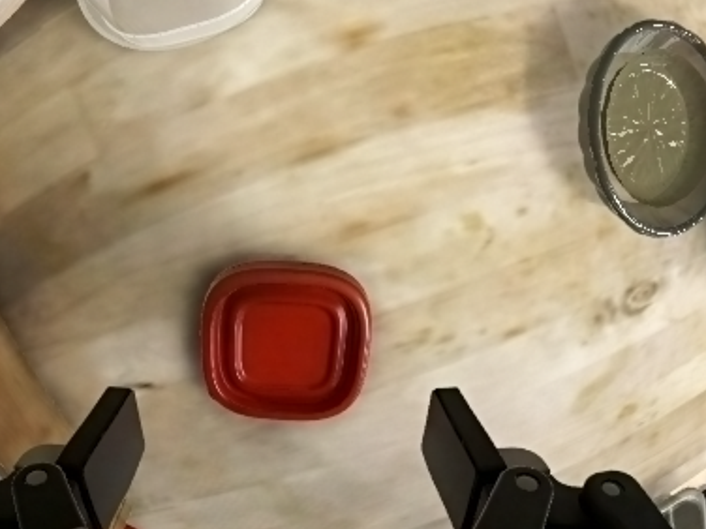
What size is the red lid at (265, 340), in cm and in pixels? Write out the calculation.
Real size ~ 6.6 cm
Opposite edges: (200, 340), (371, 340)
Apparent size = 371 - 200 = 171 px
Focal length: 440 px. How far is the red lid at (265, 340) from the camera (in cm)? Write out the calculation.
Distance from the camera = focal length * real size / apparent size = 440 * 6.6 / 171 = 17.0 cm
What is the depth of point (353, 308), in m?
0.17
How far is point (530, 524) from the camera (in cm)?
6.3
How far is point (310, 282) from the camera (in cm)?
16.0
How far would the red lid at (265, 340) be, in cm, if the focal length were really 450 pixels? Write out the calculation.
Distance from the camera = focal length * real size / apparent size = 450 * 6.6 / 171 = 17.4 cm
